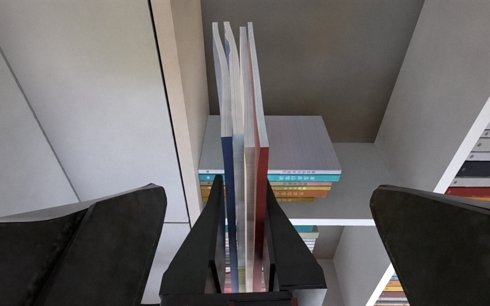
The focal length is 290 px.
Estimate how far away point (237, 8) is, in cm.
49.1
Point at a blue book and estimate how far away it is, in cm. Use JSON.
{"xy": [228, 173], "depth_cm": 15.0}
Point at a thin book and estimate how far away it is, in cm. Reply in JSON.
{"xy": [235, 103], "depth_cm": 15.1}
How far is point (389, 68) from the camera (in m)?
0.556
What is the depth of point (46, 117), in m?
0.374
